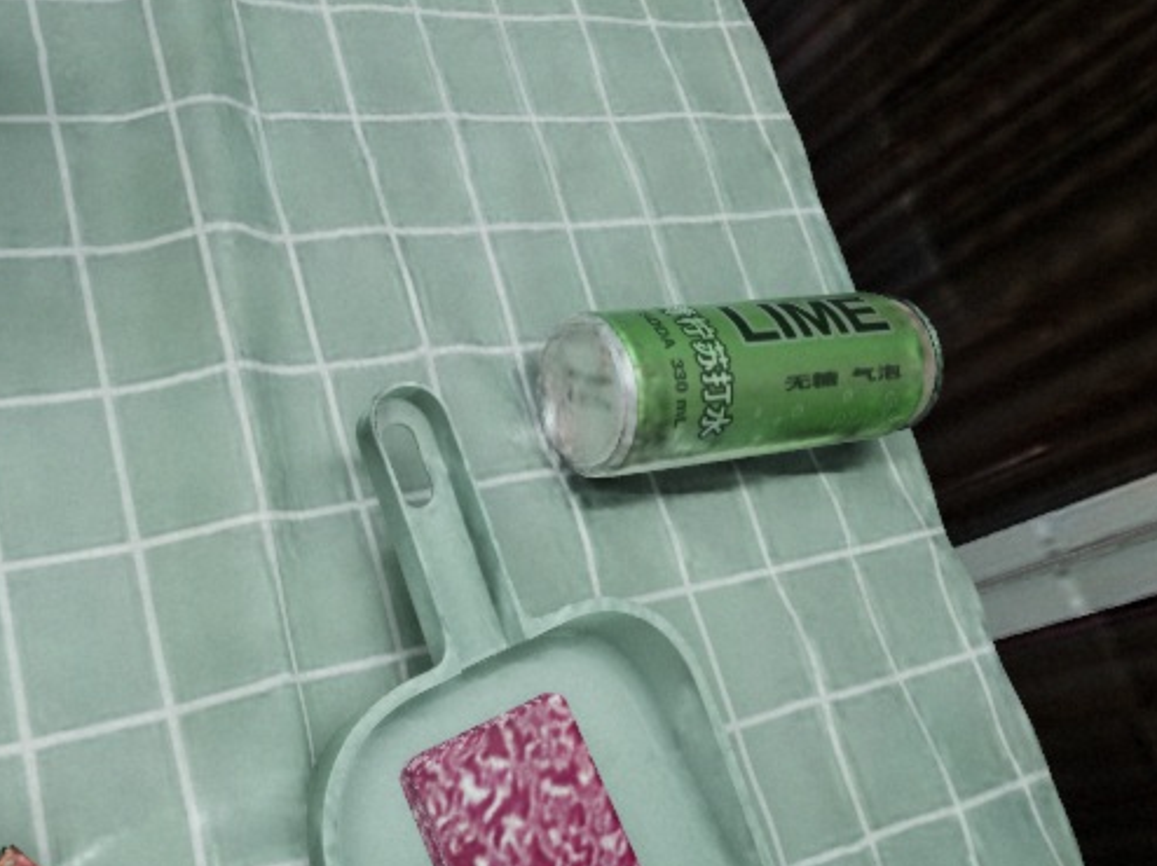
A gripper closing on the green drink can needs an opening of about 53 mm.
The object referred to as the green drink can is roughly 152 mm long.
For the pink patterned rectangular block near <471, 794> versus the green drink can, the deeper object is the green drink can.
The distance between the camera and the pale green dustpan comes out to 428 mm.
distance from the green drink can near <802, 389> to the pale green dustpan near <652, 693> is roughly 114 mm
